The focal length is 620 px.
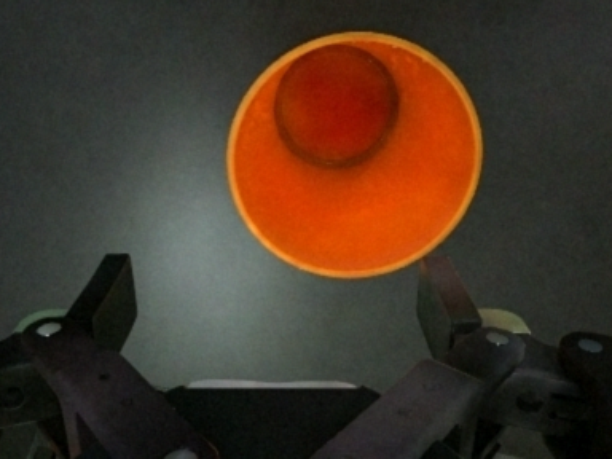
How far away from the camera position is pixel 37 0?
0.808 ft

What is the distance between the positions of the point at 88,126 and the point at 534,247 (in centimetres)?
21.0

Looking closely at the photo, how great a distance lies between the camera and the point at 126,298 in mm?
173

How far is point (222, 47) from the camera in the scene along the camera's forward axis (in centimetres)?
25.6

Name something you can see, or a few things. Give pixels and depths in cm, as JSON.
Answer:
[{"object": "orange plastic cup", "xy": [348, 187], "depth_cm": 25.4}]

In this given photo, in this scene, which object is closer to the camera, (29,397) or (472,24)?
(29,397)

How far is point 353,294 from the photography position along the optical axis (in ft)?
0.99

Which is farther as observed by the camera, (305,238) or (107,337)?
(305,238)

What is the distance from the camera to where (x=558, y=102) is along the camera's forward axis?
269mm

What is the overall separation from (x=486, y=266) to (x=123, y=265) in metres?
0.19

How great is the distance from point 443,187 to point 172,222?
13.3cm

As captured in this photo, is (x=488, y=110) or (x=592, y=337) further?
(x=488, y=110)

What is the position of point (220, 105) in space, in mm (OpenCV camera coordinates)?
(-36, -53, 265)

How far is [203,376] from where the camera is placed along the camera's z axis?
0.32m

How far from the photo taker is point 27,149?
10.64 inches

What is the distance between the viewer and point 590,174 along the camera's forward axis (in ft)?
0.93

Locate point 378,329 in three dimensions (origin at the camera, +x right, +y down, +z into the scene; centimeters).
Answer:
(3.6, 5.0, 31.2)

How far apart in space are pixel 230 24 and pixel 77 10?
0.06m
